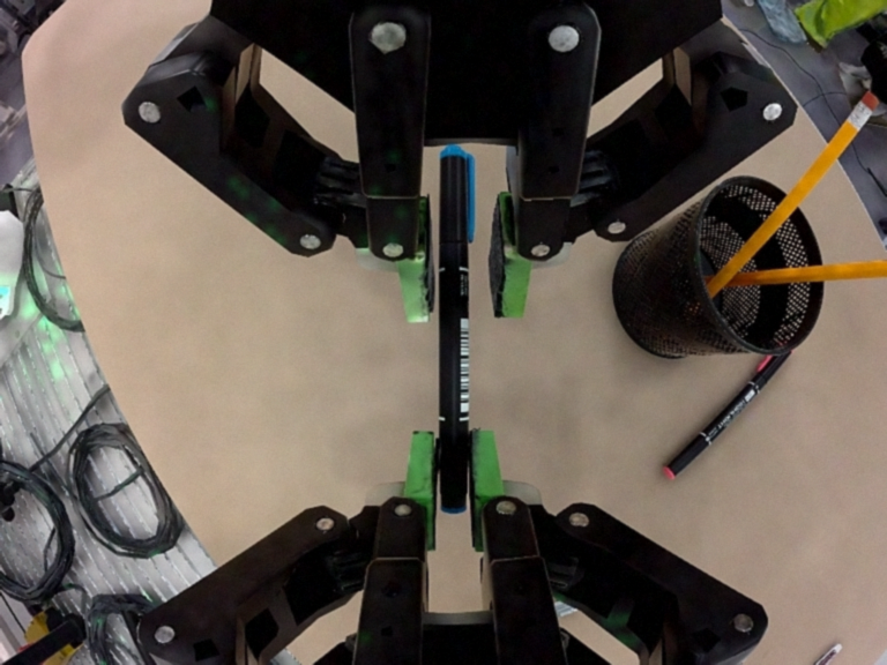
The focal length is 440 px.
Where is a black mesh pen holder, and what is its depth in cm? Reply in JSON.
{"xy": [638, 285], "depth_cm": 22.0}
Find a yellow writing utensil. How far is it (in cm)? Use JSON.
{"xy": [772, 277], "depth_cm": 18.0}
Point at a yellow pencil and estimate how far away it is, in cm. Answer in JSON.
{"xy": [748, 251], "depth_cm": 18.1}
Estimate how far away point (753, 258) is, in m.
0.211
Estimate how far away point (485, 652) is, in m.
0.068
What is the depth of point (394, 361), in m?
0.253
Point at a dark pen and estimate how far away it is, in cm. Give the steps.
Location: (456, 405)
Endpoints: (453, 241), (453, 513)
Size in the image = 513 - 241 = 272 px
Real size ≈ 9.4 cm
Depth = focal length × real size / size in the image = 440 × 9.4 / 272 = 15.2 cm
